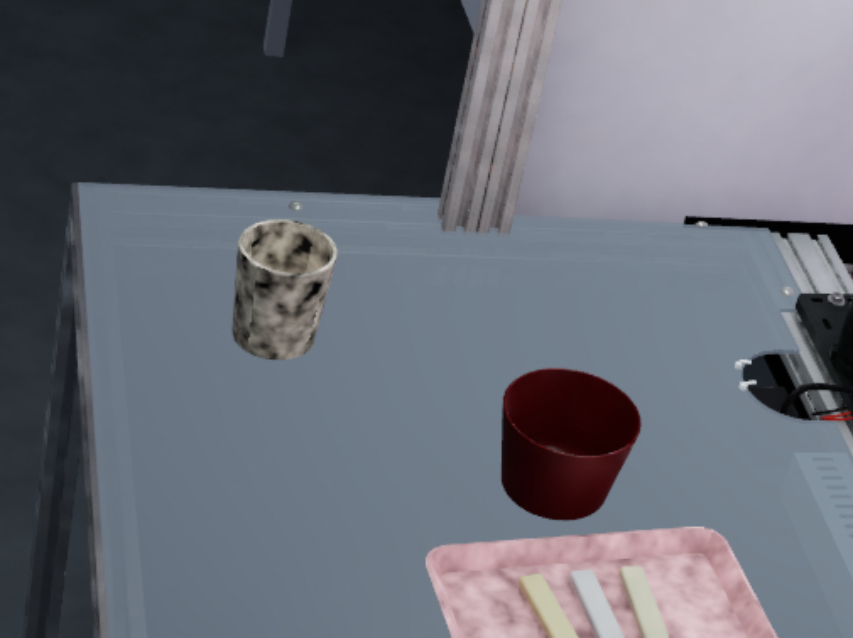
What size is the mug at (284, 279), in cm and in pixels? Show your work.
Real span ≈ 10.9 cm
Opposite edges: (279, 359), (289, 219)
Span in the image = sqrt((289 - 279)^2 + (359 - 219)^2) = 140 px
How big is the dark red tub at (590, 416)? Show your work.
Real span ≈ 11.4 cm
Opposite edges: (571, 370), (571, 519)
Span in the image = 519 - 370 = 149 px
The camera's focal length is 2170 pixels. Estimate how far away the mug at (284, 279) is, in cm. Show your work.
Distance = focal length * real span / span in the image = 2170 * 10.9 / 140 = 168.9 cm
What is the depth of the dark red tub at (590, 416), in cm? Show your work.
Distance = focal length * real span / span in the image = 2170 * 11.4 / 149 = 166.0 cm
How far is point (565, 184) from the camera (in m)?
1.936
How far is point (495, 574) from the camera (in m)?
1.525
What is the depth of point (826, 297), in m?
1.907
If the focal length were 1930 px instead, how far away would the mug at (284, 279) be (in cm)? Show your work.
Distance = focal length * real span / span in the image = 1930 * 10.9 / 140 = 150.3 cm
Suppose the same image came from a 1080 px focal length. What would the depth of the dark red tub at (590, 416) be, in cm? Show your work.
Distance = focal length * real span / span in the image = 1080 * 11.4 / 149 = 82.6 cm
